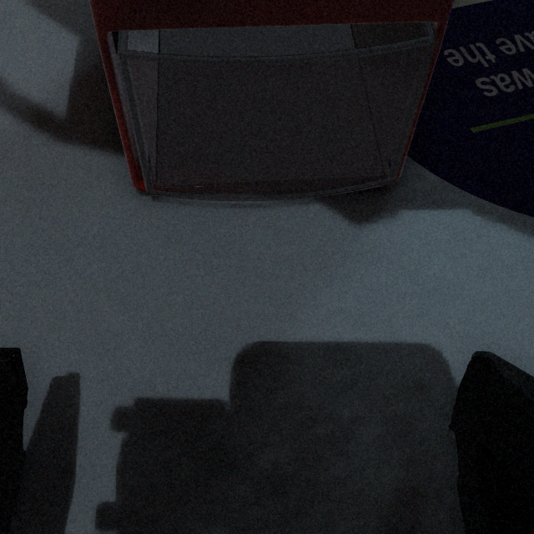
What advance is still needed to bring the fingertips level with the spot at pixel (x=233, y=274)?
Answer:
42 mm.
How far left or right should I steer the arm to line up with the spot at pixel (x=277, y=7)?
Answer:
Right 6 mm.
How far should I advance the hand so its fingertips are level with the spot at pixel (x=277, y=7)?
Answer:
42 mm.
